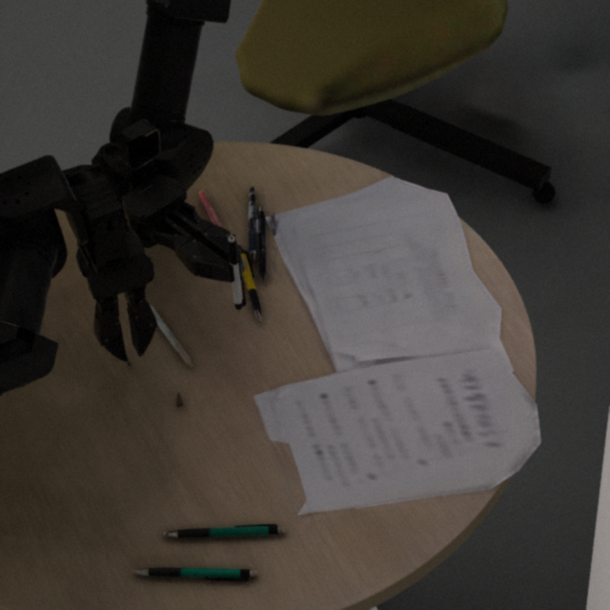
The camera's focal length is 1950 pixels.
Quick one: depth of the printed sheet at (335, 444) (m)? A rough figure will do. 2.4
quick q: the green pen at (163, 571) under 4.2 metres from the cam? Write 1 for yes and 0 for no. 1
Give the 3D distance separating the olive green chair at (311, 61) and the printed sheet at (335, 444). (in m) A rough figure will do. 1.1
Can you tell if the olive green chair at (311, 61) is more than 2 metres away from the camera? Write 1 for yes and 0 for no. 1
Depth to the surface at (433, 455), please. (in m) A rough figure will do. 2.4
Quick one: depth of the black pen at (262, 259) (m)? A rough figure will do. 2.6
